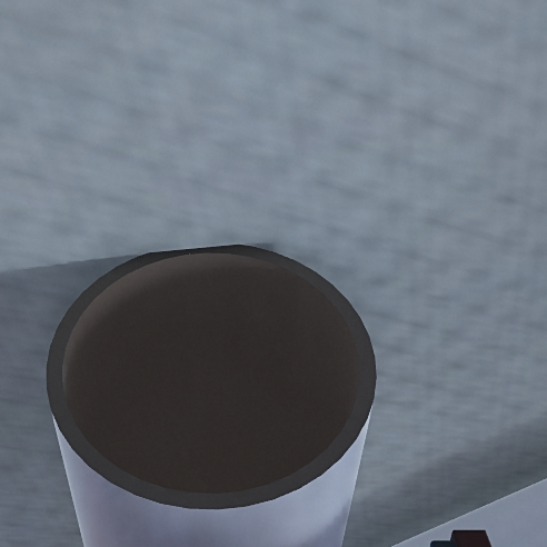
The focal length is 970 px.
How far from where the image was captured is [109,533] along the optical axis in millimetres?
119

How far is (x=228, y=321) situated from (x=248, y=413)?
23mm

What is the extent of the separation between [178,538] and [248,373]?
0.140 feet

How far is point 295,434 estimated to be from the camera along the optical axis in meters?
0.16

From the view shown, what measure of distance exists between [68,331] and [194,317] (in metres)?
0.02

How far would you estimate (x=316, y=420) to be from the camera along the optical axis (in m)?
0.15

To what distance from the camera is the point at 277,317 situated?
138 millimetres

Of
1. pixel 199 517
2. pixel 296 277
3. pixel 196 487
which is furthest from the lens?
pixel 196 487

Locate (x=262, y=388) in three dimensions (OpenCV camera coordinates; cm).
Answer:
(-0.2, 1.8, 15.3)

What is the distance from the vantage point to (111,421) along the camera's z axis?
0.15 metres

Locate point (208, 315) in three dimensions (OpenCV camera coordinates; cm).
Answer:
(-0.9, 0.6, 14.1)

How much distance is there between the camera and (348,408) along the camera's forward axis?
0.13m

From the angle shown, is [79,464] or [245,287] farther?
[245,287]

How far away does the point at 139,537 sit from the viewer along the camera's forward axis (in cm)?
11.4

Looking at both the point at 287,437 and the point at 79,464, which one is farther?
the point at 287,437

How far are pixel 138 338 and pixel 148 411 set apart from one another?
19 millimetres

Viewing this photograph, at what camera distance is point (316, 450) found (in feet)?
0.50
